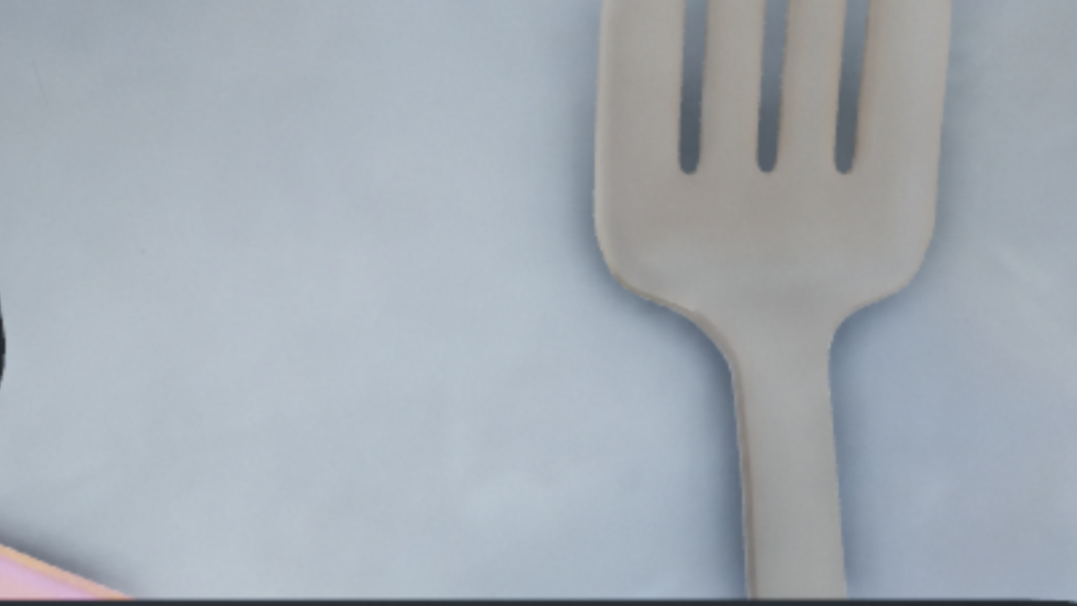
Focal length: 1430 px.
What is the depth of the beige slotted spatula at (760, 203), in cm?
32.1
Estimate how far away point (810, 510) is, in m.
0.297
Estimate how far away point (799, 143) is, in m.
0.313
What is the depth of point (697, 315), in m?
0.314
